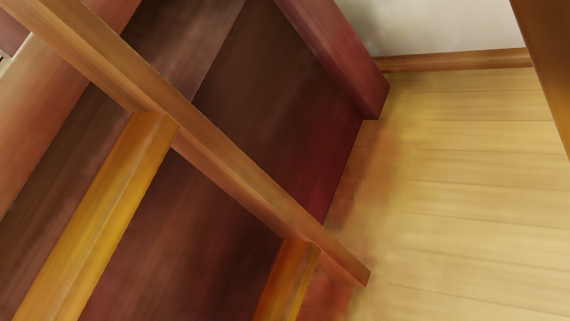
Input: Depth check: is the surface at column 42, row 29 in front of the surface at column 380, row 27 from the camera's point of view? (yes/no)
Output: Yes.
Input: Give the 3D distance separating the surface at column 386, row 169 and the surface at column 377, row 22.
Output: Approximately 9.9 in.
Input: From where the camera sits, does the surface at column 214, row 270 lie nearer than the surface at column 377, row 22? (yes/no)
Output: Yes.
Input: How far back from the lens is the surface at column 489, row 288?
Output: 31.0 in.
